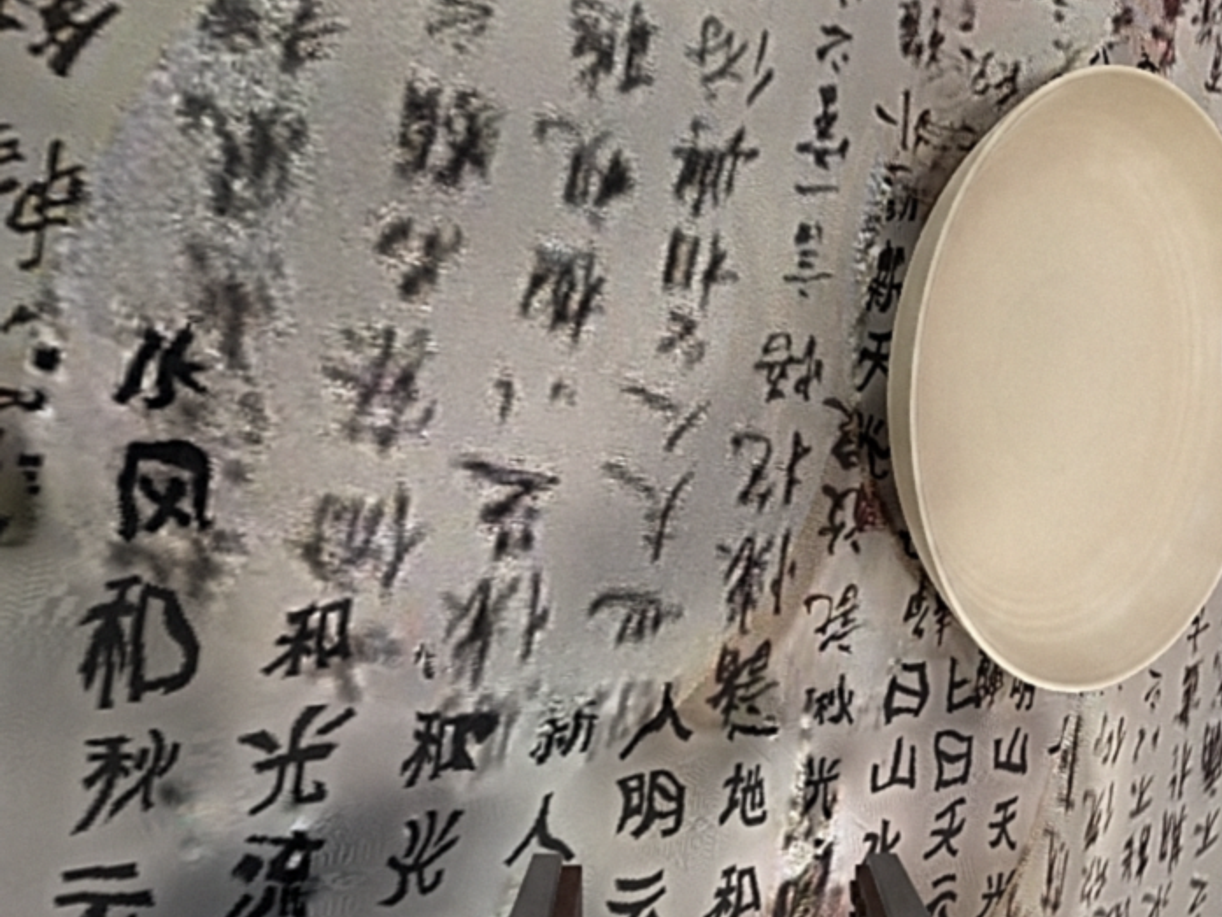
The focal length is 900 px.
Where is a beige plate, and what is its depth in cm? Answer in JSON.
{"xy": [1131, 202], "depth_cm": 32.0}
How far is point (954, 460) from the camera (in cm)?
27.7
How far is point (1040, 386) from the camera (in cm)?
29.9
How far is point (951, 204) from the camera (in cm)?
23.6
